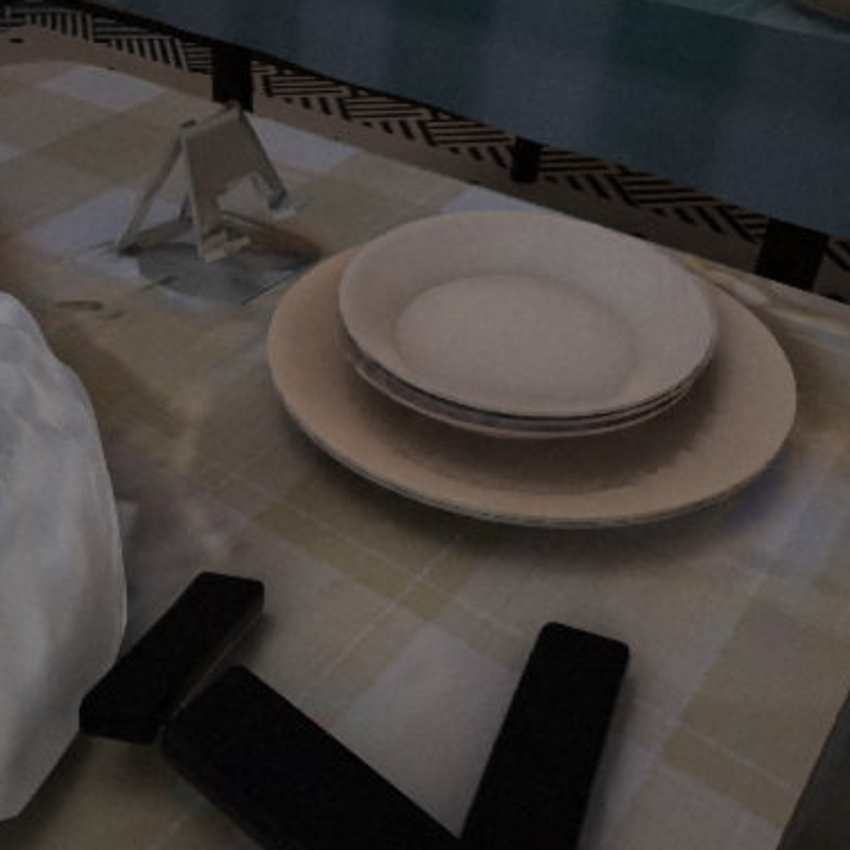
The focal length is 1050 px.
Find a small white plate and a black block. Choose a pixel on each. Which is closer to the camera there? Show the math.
Small white plate: pixel (552, 285), depth ≈ 44.5 cm
Black block: pixel (552, 772), depth ≈ 25.9 cm
Compare the depths: 25.9 < 44.5
Answer: black block
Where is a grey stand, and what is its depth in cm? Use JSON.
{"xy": [215, 152], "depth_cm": 45.2}
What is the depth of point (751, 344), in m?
0.40
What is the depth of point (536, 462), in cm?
37.4
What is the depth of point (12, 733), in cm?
25.4
